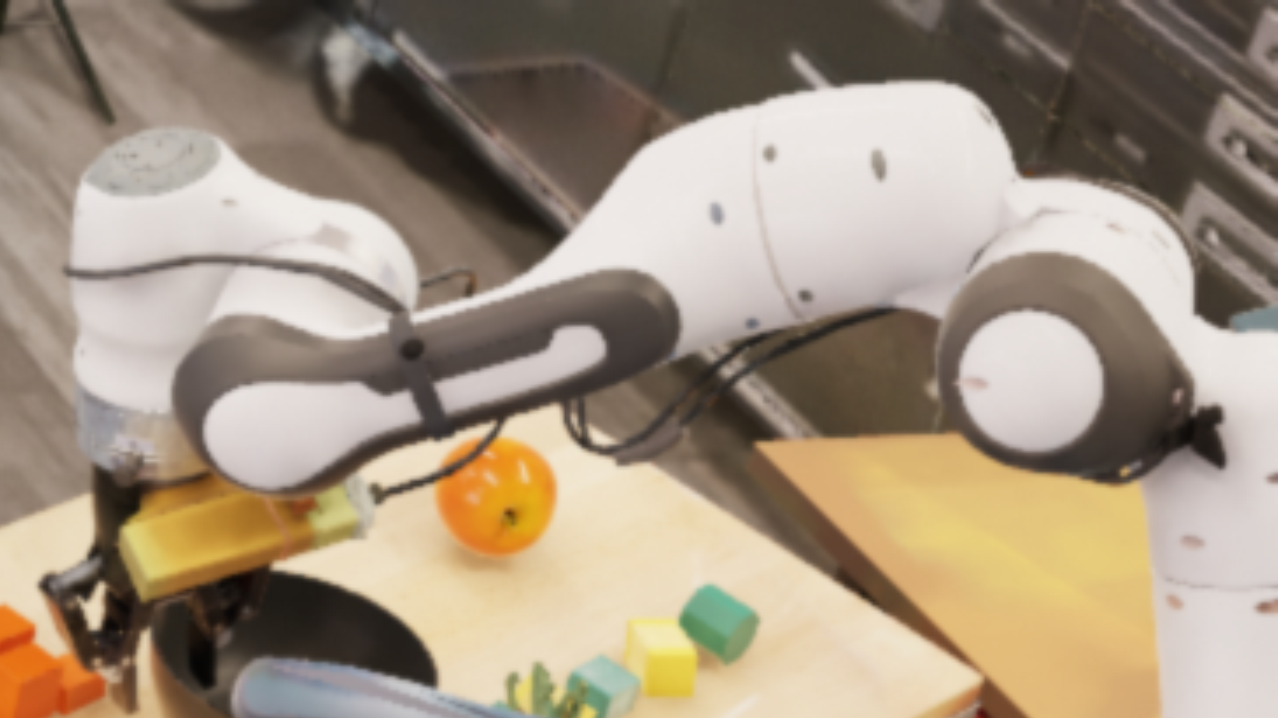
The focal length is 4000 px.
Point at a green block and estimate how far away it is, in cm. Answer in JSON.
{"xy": [723, 639], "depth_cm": 250.3}
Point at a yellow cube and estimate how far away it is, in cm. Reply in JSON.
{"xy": [677, 674], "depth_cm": 246.7}
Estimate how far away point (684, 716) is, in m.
2.46
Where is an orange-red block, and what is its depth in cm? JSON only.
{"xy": [40, 674], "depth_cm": 227.2}
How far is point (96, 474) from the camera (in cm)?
215.0
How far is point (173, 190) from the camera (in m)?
2.02
